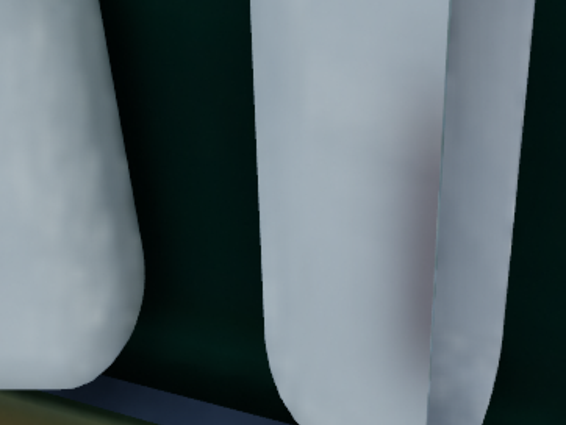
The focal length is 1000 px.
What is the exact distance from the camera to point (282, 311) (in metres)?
0.164

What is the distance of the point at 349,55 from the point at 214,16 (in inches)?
2.19

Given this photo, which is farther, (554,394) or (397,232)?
(554,394)

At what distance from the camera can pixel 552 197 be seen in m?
0.170

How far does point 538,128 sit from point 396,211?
0.126 feet

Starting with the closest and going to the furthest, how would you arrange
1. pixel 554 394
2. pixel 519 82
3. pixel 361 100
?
pixel 361 100 < pixel 519 82 < pixel 554 394

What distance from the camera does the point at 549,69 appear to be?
6.29 inches

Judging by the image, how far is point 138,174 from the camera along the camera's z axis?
210 millimetres

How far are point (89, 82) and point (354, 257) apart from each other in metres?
0.064

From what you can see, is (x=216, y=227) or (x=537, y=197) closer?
(x=537, y=197)

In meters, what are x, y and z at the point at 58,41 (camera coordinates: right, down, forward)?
(-0.038, -0.029, 0.173)

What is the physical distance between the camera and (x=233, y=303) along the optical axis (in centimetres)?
21.4

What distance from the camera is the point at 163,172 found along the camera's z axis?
206 millimetres

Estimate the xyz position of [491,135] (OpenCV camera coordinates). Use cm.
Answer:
(3.5, -1.3, 16.8)

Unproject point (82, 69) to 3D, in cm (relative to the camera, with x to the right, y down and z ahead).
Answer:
(-3.5, -2.5, 18.0)

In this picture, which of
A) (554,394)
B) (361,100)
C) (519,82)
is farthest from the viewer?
(554,394)

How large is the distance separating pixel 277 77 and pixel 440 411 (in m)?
0.079

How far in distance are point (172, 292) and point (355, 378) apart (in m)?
0.071

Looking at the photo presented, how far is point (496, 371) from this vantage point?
0.616 ft

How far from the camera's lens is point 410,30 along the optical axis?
128 mm

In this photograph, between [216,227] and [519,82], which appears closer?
[519,82]

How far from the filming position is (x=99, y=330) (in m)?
0.197

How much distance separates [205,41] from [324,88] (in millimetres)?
54
